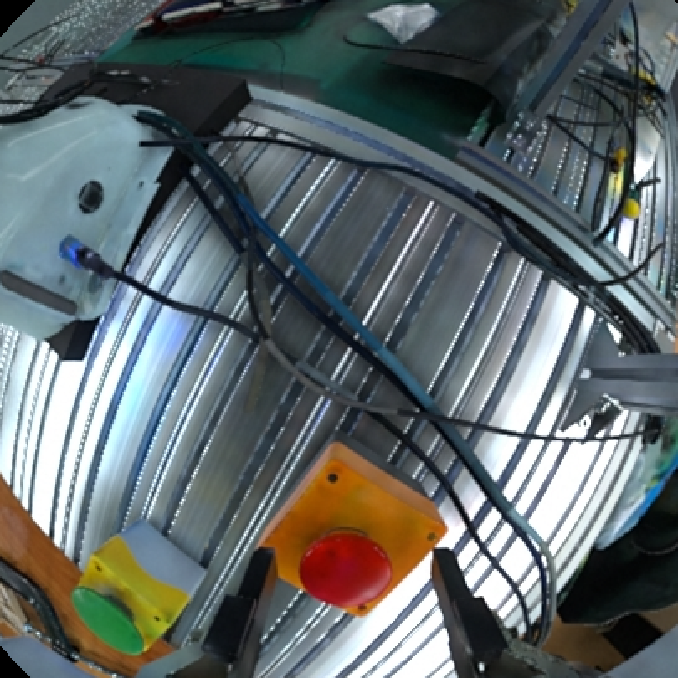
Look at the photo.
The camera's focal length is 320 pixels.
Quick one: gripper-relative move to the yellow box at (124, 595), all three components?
The gripper-frame move from the fingertips to the yellow box at (124, 595) is 0.148 m to the left, 0.067 m down and 0.009 m forward.

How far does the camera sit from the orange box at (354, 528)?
The orange box at (354, 528) appears at a camera distance of 0.131 m.

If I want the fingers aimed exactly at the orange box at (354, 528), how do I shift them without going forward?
Getting the TCP in line with the orange box at (354, 528) takes 0.001 m to the right and 0.011 m up.

